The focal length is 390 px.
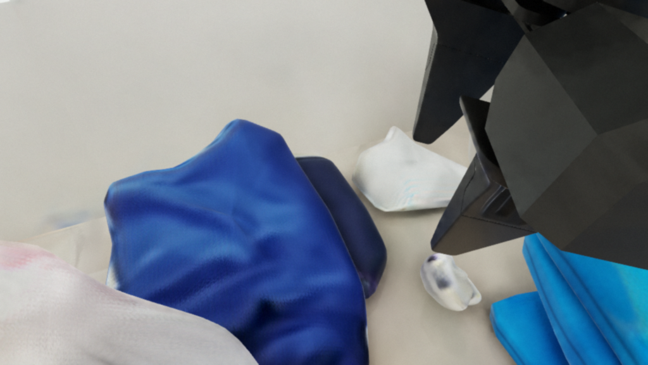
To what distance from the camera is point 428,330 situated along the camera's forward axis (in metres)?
0.258

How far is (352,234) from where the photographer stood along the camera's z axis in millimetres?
303

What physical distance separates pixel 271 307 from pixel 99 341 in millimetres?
89

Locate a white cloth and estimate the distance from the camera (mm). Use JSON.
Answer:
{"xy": [386, 172], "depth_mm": 383}

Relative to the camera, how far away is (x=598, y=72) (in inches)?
2.44

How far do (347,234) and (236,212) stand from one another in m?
0.085

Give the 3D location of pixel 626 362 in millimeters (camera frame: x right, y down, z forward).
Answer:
(123, 73, 160)

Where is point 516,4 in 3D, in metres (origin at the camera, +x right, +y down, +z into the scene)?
(0.054, -0.050, 0.110)

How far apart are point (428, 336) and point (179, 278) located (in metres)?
0.166

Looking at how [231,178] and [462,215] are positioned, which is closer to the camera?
[462,215]

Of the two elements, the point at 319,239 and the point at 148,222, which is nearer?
the point at 319,239

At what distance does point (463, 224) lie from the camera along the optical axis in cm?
13.2

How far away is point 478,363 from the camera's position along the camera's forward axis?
0.773 feet

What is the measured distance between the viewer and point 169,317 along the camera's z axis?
0.576 ft

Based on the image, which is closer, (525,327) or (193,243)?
(525,327)

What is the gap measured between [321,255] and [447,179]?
164 mm

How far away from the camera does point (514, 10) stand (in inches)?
4.37

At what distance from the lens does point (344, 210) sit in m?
0.327
